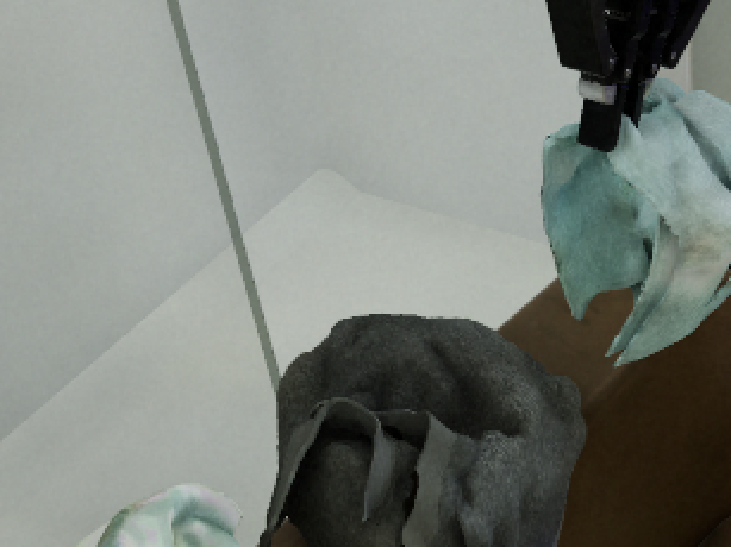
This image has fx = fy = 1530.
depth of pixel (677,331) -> 889 mm
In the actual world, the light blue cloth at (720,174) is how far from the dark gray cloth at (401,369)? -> 218 mm
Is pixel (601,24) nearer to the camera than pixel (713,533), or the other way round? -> pixel (601,24)
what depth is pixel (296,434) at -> 878 mm
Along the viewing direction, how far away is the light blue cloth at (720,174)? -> 832 mm
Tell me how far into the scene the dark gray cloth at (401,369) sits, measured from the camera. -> 901 mm
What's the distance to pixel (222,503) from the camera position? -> 861 mm
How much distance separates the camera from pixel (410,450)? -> 860 mm
